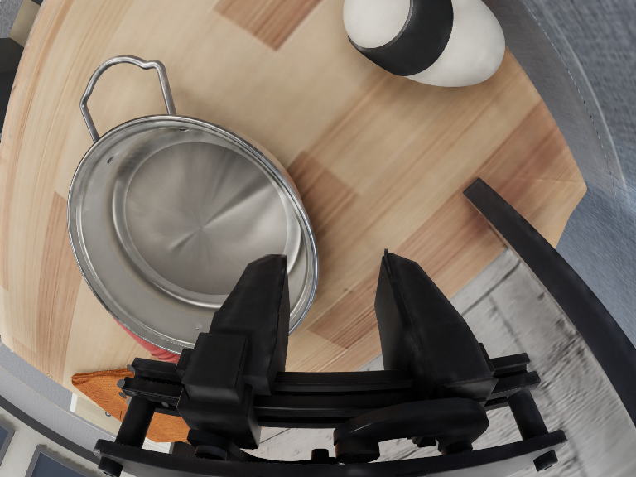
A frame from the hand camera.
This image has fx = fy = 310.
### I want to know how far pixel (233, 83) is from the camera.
Pixel (233, 83) sits 10.1 cm from the camera.

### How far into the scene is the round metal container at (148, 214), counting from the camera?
The depth of the round metal container at (148, 214) is 12.3 cm.

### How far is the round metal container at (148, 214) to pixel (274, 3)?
The actual distance between the round metal container at (148, 214) and pixel (274, 3) is close to 9.9 cm.

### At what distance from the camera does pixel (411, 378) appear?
From where the picture was taken, pixel (411, 378) is about 6.2 cm away.

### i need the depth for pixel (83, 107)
Measured from the camera, pixel (83, 107) is 7.7 cm away.

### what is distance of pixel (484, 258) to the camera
Seen from the camera, pixel (484, 258) lies at a depth of 14.5 cm.

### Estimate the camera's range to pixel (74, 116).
Pixel (74, 116) sits 9.9 cm from the camera.

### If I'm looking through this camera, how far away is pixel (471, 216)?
The distance between the lens and pixel (471, 216) is 13.3 cm.

